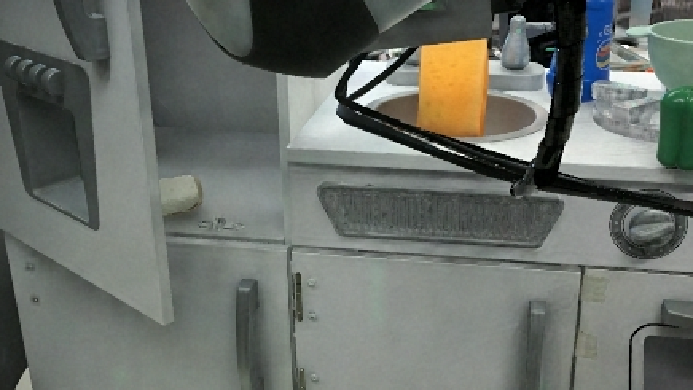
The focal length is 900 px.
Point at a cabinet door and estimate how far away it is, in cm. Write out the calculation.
Position in the image: (394, 366)
Edges: (295, 335), (571, 361)
Apparent span = √((571 - 295)² + (361 - 335)²) = 277 px
True span ≈ 23.7 cm
Distance from the camera = focal length · true span / apparent span = 900 · 23.7 / 277 = 77.0 cm
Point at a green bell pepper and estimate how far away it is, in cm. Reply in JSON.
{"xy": [685, 126], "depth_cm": 64.6}
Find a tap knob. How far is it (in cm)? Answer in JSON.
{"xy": [508, 59], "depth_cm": 87.6}
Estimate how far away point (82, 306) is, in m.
0.798
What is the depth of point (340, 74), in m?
0.894
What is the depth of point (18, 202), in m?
0.733
